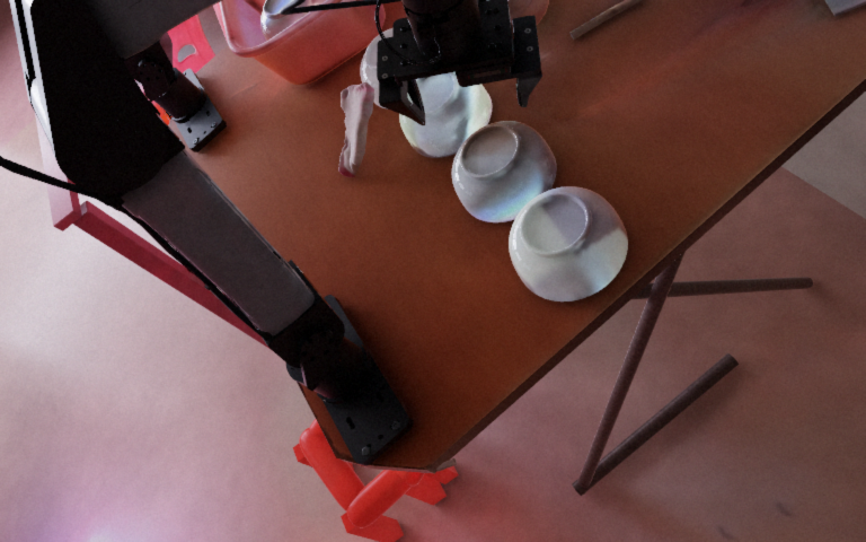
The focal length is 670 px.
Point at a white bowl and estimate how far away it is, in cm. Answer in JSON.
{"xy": [566, 250], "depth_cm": 60.9}
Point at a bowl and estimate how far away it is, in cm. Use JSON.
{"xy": [497, 165], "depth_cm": 69.8}
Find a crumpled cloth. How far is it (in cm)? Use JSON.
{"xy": [362, 106], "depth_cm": 77.7}
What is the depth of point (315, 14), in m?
0.875
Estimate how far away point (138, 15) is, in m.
0.378
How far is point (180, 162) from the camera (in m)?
0.444
